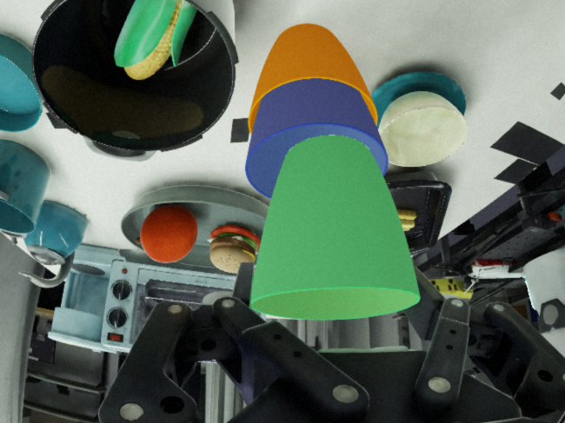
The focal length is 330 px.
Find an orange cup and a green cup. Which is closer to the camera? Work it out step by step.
Orange cup: pixel (330, 56), depth ≈ 17.2 cm
Green cup: pixel (346, 272), depth ≈ 11.4 cm
Depths: 11.4 < 17.2
Answer: green cup
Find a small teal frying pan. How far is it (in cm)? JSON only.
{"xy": [3, 89], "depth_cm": 23.7}
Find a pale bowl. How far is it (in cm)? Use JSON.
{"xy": [441, 124], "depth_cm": 27.1}
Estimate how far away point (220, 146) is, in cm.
33.9
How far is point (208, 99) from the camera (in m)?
0.20
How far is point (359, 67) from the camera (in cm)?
24.1
